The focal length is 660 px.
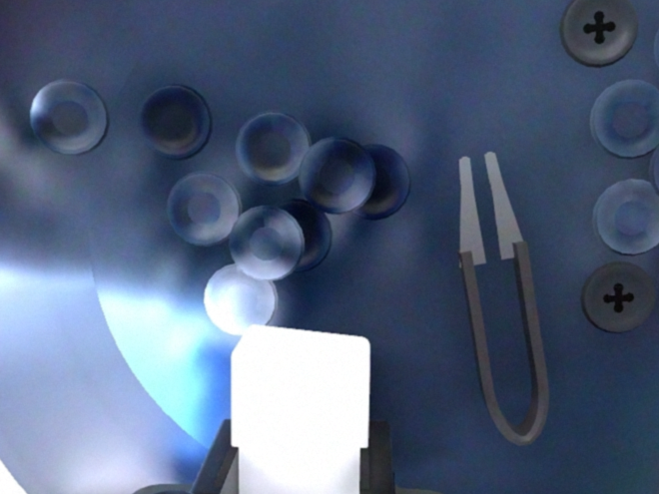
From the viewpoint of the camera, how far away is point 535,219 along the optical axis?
17.3 centimetres

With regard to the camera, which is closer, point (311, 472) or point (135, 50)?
point (311, 472)

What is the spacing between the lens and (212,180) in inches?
6.74

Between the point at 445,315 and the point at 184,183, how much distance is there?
0.08 meters

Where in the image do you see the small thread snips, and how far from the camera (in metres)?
(472, 234), 0.169 metres

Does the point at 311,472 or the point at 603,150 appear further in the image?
the point at 603,150

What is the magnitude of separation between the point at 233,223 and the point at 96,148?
41 millimetres

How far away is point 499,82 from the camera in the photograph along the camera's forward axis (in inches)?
6.63

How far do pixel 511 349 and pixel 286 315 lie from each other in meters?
0.06

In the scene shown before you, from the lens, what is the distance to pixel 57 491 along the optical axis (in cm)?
17.7

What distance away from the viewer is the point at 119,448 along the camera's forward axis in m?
0.18

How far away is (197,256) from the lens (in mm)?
178

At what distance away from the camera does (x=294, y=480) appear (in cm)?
14.3

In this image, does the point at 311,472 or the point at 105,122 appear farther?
the point at 105,122

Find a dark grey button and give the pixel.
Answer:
(587, 25)

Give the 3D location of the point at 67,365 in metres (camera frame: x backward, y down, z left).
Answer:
(-0.181, 0.033, 0.072)

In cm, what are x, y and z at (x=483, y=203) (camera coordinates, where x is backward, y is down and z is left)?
(-17.3, -1.2, -4.0)

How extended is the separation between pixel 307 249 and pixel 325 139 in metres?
0.03

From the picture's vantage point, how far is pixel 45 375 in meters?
0.18
